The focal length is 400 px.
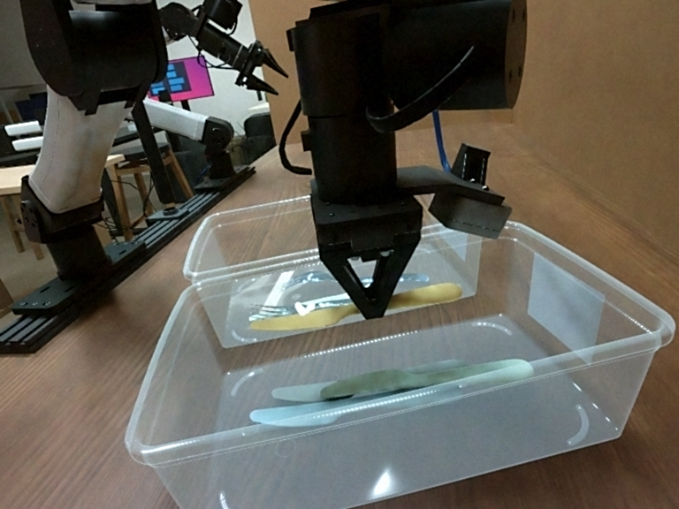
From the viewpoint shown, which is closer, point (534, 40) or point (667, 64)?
point (667, 64)

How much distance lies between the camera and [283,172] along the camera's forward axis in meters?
1.117

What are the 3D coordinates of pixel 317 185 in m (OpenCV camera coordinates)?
(-0.014, -0.046, 0.263)

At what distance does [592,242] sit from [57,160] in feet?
2.132

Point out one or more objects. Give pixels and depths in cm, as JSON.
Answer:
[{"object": "yellow knife", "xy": [316, 322], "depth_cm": 31.0}]

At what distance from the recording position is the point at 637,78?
0.541 metres

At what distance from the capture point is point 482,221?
0.263 metres

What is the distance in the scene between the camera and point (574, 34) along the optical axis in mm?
749

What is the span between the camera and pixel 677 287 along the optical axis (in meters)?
0.412

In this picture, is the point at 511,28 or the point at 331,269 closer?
the point at 511,28

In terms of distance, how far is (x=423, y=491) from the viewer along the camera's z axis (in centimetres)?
25.9

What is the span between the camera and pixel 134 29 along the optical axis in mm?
346

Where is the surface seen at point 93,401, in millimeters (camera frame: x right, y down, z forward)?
(-235, 141, 379)

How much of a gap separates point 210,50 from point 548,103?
2.552 ft

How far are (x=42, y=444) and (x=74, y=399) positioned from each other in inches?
1.96

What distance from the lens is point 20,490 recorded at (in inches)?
11.88

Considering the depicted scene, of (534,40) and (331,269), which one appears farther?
(534,40)

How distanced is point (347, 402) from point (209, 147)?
802mm
